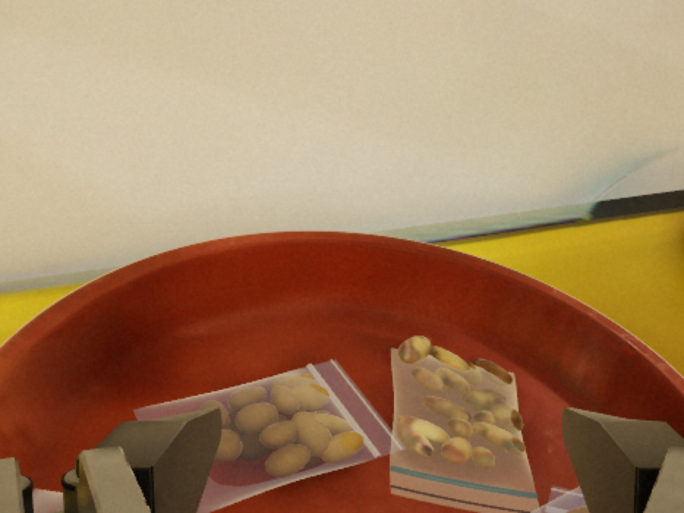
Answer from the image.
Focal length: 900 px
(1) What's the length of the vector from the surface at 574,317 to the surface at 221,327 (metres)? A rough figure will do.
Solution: 0.14
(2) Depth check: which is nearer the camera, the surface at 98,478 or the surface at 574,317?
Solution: surface at 98,478
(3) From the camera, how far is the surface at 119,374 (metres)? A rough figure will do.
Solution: 0.33
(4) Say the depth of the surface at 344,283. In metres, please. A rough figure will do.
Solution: 0.37
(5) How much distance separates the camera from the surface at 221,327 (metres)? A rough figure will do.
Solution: 0.36
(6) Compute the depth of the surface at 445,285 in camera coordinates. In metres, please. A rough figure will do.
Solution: 0.37
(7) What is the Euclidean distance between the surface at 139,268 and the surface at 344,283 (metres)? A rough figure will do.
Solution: 0.08
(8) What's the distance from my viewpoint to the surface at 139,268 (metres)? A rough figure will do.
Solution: 0.34
